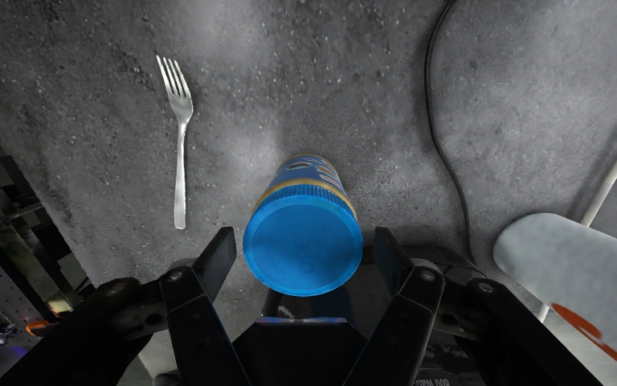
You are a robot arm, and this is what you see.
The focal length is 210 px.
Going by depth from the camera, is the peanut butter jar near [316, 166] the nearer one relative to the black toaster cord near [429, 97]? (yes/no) Yes.
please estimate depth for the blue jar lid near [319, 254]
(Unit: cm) 12.6 centimeters.
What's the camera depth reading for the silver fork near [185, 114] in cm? 20.9 centimeters.
